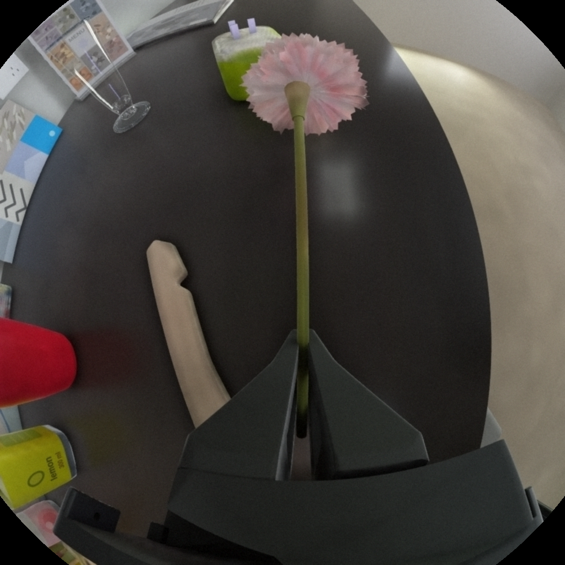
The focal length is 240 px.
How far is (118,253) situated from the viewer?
173 millimetres

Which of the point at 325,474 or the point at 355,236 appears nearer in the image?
the point at 325,474

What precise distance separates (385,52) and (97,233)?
0.419 metres

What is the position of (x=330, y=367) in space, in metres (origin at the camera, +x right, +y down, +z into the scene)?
(0.015, 0.026, 0.071)

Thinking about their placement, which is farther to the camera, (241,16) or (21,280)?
(241,16)

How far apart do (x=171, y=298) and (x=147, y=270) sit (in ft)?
0.125

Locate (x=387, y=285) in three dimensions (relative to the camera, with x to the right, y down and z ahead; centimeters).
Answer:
(6.9, 0.2, 15.0)

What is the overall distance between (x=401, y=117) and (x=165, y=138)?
0.766 feet

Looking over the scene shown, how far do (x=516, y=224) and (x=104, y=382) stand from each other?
1.665 meters

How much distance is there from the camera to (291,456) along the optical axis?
0.077 meters

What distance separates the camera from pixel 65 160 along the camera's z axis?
218mm

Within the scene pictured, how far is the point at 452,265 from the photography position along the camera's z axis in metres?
0.148

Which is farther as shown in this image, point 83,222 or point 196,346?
point 83,222

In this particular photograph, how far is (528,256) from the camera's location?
0.839 metres

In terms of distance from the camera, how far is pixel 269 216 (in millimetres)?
167

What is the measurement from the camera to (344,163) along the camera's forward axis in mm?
171

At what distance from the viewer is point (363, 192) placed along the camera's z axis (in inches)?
6.49
